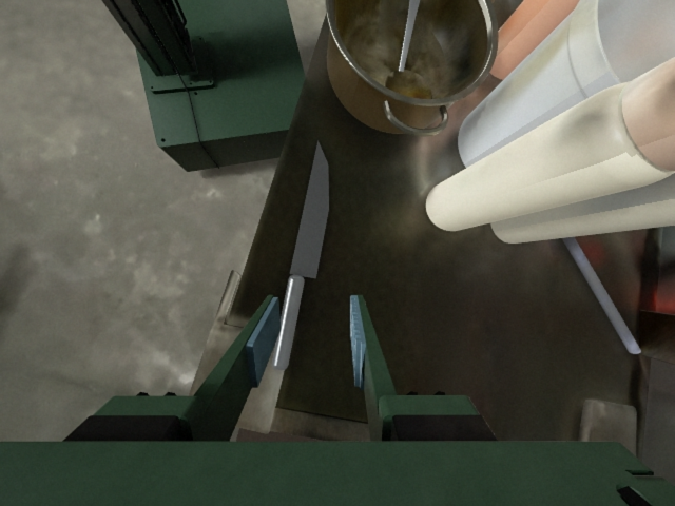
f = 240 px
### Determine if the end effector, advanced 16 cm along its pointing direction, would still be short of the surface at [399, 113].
Yep

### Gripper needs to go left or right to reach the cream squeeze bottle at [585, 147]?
right

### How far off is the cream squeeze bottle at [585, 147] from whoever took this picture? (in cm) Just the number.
16.2

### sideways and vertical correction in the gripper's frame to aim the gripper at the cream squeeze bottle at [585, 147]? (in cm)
right by 18.1, up by 10.1

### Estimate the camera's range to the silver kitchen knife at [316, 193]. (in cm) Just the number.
31.8

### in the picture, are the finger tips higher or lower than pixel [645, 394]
Higher

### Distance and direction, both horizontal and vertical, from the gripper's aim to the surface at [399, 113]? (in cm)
right by 8.9, up by 16.1

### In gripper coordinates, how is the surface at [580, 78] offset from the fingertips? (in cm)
right by 22.1, up by 16.4, forward by 10.5

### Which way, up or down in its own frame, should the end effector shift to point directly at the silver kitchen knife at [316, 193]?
up

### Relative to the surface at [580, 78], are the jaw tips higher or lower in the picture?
Lower

